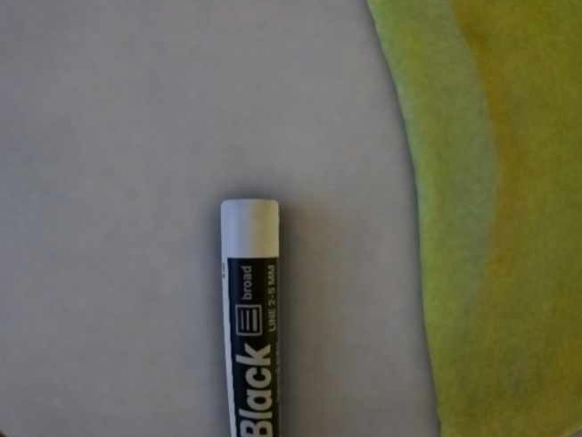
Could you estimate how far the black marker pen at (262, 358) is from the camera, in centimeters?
The depth of the black marker pen at (262, 358) is 11.2cm.
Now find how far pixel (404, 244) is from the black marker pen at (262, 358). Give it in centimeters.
Measured point to point, the black marker pen at (262, 358) and pixel (404, 244) are 6.2cm apart.
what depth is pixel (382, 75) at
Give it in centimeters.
Pixel (382, 75) lies at roughly 13.4cm from the camera.
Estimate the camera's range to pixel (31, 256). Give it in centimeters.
In camera coordinates, pixel (31, 256) has a depth of 13.1cm.
